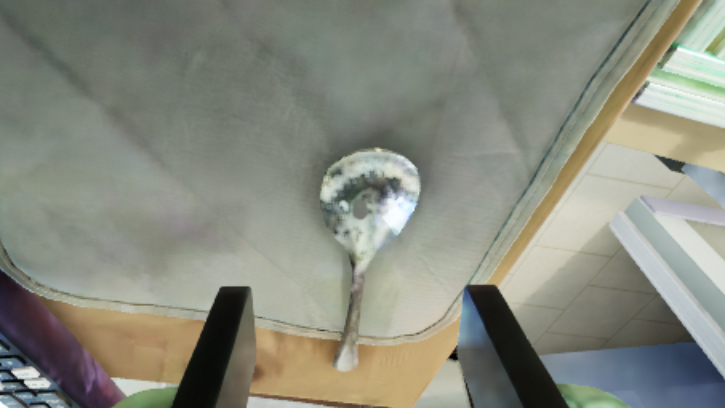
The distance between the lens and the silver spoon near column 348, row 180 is 146 mm.
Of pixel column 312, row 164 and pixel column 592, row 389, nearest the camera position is pixel column 592, row 389.
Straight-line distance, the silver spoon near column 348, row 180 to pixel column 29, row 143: 108 mm.
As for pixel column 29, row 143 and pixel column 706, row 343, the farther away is pixel column 706, row 343.
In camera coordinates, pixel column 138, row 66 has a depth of 119 mm.
